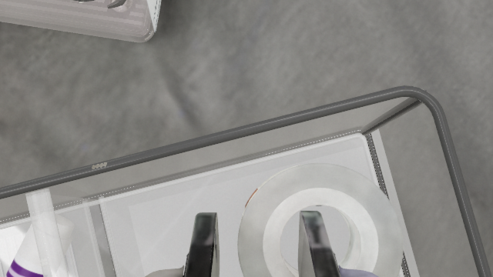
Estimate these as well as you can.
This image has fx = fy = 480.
side shift to align with the surface at (48, 161) (inches; use signs: + is right) ... -3.1
side shift to align with the surface at (346, 65) (inches; use signs: + is right) ... 1.3
side shift to align with the surface at (333, 28) (inches; count right as positive) ... 1.1
the surface at (48, 161) forward separation from the gripper tips along the tool axis (inches) ... 1.2
the surface at (48, 161) up/down from approach axis (gripper frame) (inches; positive means up) ... 0.5
depth at the surface at (333, 28) (inches) ... 7.1
forward gap from the fingertips along the tool axis to the surface at (346, 65) (inches) ... 1.7
